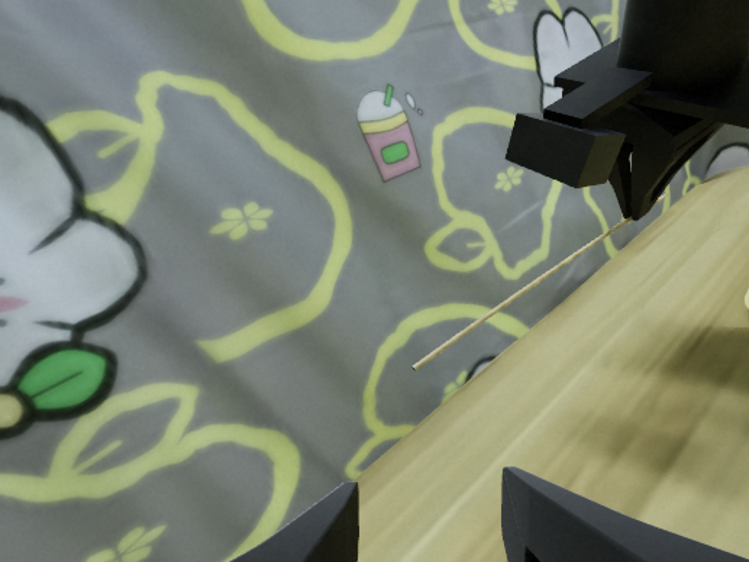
left or right from the gripper to the spot at (509, 455): right
jaw tip to the spot at (432, 525) distance: 19 cm
tool tip to the spot at (509, 455) along axis: 18 cm
